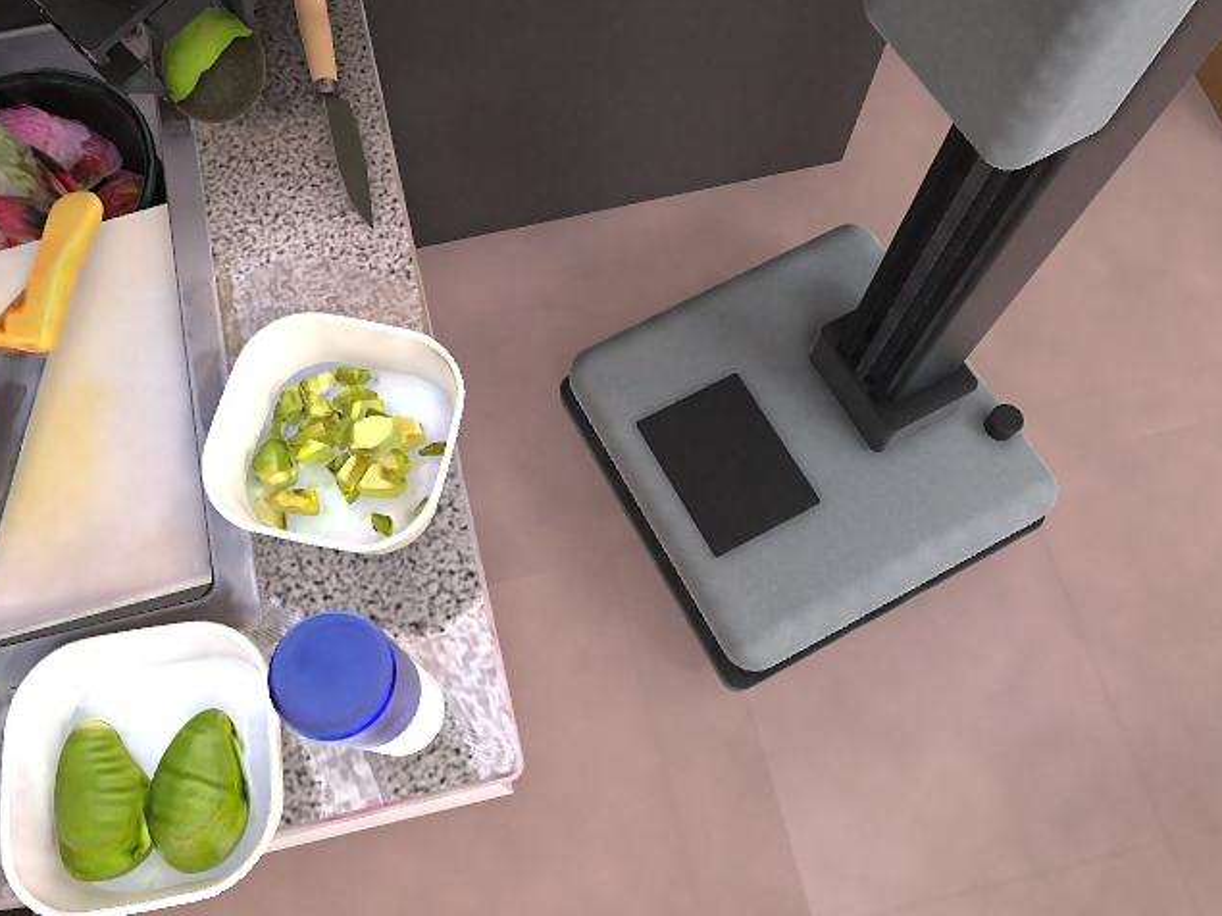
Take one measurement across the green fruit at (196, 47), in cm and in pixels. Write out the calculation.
Real size ≈ 5.7 cm
Edges: (164, 80), (231, 13)
Apparent size = √((231 - 164)² + (80 - 13)²) = 95 px
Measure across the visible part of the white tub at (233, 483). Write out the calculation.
Real size ≈ 13.1 cm
Edges: (307, 542), (357, 319)
Apparent size = √((357 - 307)² + (542 - 319)²) = 229 px
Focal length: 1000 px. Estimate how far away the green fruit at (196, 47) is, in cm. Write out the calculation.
Distance = focal length × real size / apparent size = 1000 × 5.7 / 95 = 60.0 cm
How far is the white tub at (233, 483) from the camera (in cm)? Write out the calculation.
Distance = focal length × real size / apparent size = 1000 × 13.1 / 229 = 57.2 cm
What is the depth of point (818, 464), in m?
1.243
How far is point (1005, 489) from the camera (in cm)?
122.6
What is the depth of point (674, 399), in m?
1.279
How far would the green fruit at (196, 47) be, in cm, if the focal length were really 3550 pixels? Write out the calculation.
Distance = focal length × real size / apparent size = 3550 × 5.7 / 95 = 213.0 cm
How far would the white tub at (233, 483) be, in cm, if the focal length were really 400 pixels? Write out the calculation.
Distance = focal length × real size / apparent size = 400 × 13.1 / 229 = 22.9 cm
